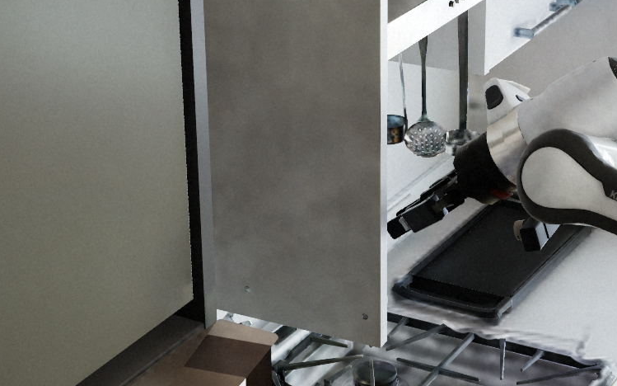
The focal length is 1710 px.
**Question:** What's the distance to the hanging ladle @ (x=458, y=135) from the camera position? In metres, please.
**Answer:** 2.87 metres.

**Question:** What's the distance to the hanging slotted spoon @ (x=424, y=117) from the camera position? In metres, please.
**Answer:** 2.89 metres.

**Question:** What's the distance to the point at (x=292, y=232) from the camera position? In metres, please.
**Answer:** 2.02 metres.

**Question:** What's the distance to the point at (x=287, y=265) from the camera position? In metres, please.
**Answer:** 2.04 metres.

**Question:** What's the distance to the point at (x=604, y=353) from the camera position? In metres, please.
**Answer:** 3.02 metres.

**Question:** What's the distance to the point at (x=569, y=227) from the camera position? In metres, please.
**Answer:** 3.45 metres.

